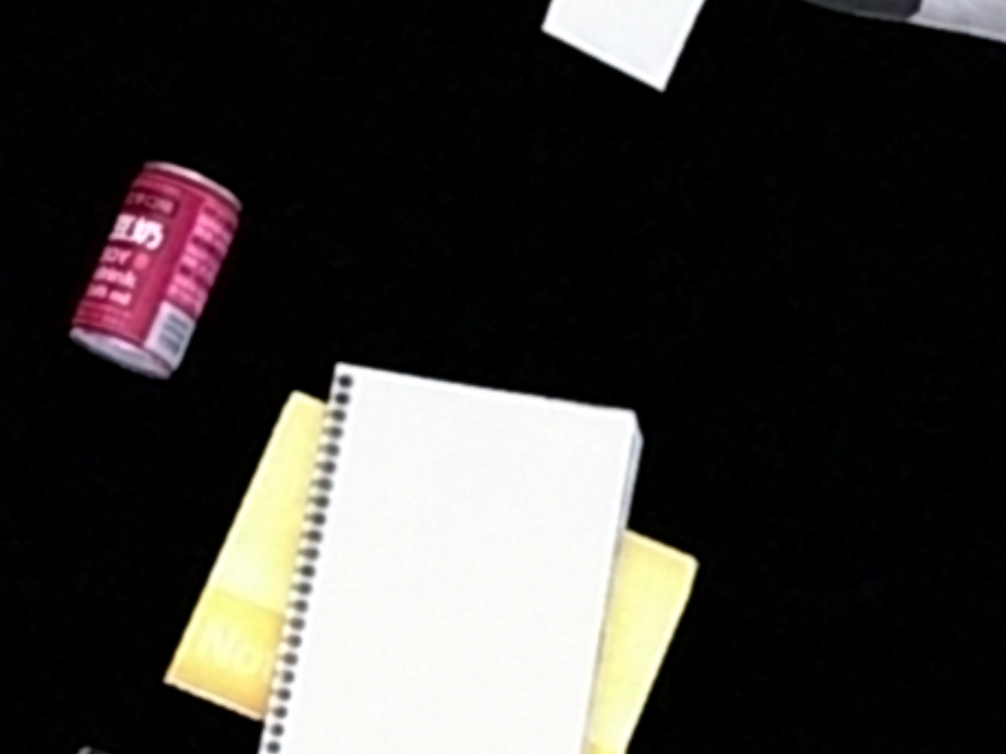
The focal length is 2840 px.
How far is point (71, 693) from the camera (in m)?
1.310
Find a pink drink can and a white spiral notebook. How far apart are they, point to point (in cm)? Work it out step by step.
Pink drink can: at (167, 204), depth ≈ 129.4 cm
White spiral notebook: at (467, 619), depth ≈ 132.4 cm
Difference in the image plane ≈ 23.2 cm
Depth difference = 132.4 − 129.4 = 3.0 cm
Total distance = √(difference in the image plane² + depth difference²) = √(23.2² + 3.0²) = 23.4 cm
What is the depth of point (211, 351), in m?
1.340
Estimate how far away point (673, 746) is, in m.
1.347
